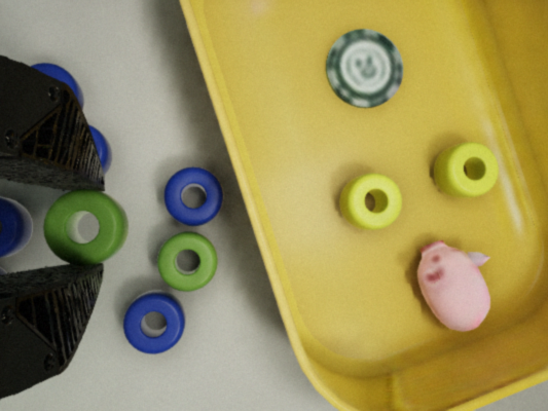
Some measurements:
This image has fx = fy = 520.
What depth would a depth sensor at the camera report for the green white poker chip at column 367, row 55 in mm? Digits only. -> 271
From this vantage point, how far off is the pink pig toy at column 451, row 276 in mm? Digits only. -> 249
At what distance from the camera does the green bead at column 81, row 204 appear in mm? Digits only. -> 186
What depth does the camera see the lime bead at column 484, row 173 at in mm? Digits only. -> 260
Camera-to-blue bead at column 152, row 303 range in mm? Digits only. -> 237
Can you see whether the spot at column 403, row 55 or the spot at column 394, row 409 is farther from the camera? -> spot at column 403, row 55
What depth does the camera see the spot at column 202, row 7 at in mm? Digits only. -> 264
